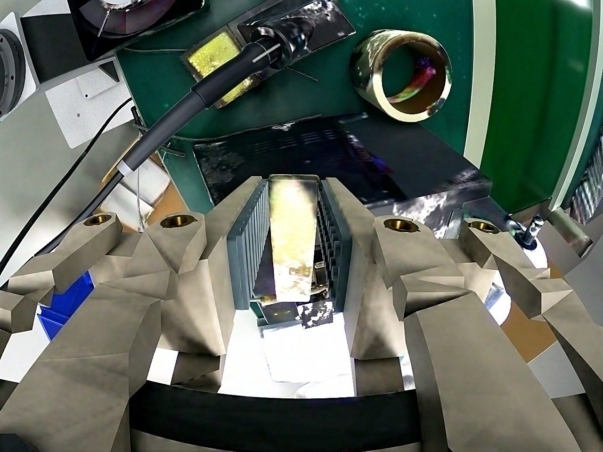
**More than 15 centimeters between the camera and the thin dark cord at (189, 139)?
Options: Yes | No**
Yes

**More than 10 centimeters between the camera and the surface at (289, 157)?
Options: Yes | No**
Yes

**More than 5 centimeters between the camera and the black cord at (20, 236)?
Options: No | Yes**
Yes

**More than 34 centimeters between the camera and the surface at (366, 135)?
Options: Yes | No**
No

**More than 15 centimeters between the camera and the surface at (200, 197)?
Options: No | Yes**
Yes

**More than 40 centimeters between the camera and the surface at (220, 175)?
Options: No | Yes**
No

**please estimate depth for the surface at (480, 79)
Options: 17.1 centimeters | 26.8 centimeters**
26.8 centimeters

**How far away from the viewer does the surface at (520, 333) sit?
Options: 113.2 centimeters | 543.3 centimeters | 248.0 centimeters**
113.2 centimeters

